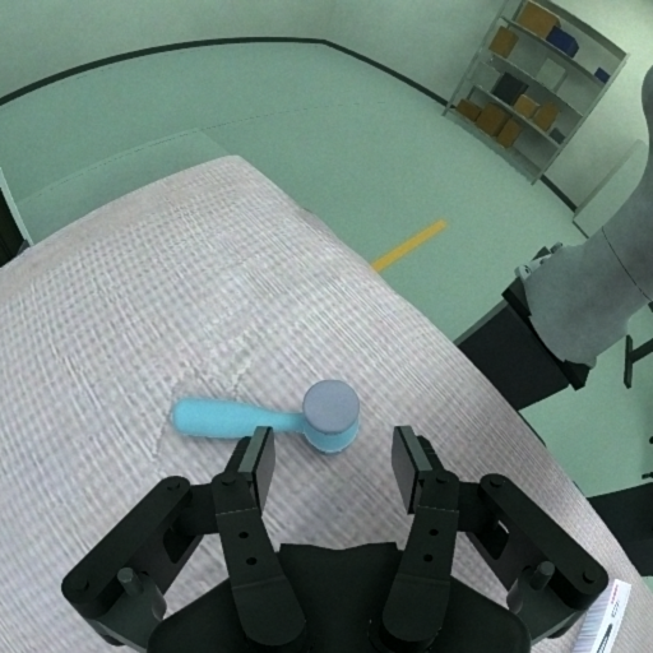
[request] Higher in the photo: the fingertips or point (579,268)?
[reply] Point (579,268).
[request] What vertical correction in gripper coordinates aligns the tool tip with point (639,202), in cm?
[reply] Up by 16.7 cm.
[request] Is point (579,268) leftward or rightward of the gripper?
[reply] Right.
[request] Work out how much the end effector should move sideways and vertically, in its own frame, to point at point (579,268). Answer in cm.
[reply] Right by 29.2 cm and up by 8.8 cm.
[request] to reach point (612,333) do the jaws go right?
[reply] Yep.
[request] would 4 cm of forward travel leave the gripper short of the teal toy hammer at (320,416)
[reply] Nope.
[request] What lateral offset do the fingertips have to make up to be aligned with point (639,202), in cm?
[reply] Right by 32.4 cm.
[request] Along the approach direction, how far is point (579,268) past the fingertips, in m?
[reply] Approx. 0.177 m.
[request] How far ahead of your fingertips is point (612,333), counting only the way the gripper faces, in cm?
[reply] Approx. 15.9 cm.
